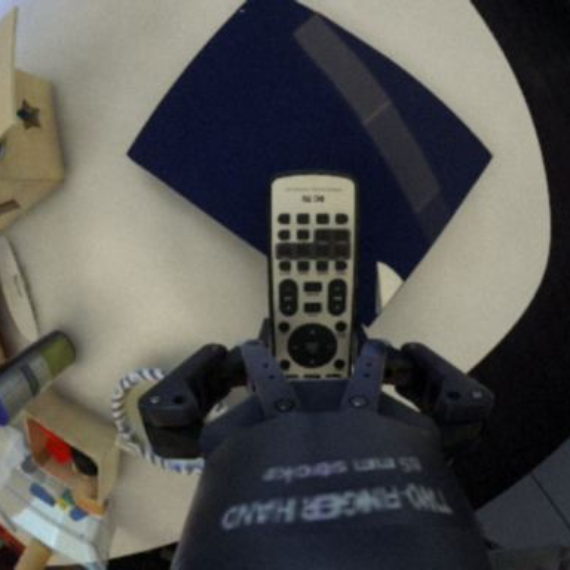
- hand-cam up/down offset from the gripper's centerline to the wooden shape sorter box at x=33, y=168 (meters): up: 0.138
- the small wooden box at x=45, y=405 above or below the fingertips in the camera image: below
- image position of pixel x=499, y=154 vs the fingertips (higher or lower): higher
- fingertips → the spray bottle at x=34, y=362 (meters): 0.289
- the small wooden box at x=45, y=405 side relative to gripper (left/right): left
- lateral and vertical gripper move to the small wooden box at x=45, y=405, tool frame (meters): left: 0.346; down: 0.146
